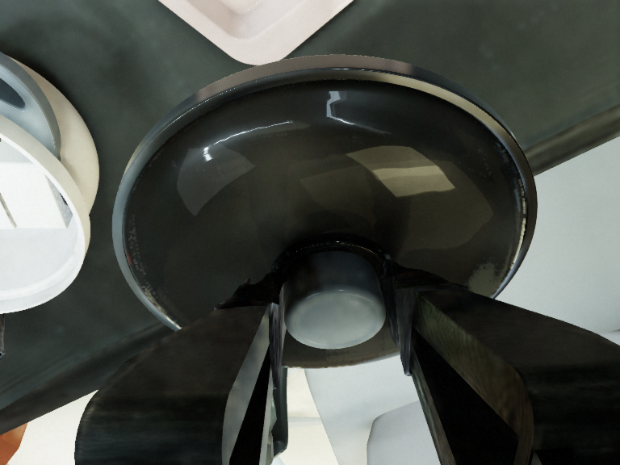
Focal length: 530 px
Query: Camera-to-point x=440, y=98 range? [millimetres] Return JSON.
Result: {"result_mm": 120}
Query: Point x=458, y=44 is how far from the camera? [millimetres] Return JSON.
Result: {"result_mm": 229}
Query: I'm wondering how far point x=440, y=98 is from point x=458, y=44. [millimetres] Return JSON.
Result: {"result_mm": 125}
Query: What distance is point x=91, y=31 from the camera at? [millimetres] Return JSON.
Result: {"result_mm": 217}
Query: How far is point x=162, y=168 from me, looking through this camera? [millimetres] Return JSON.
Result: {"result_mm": 127}
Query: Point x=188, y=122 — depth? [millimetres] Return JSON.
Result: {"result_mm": 122}
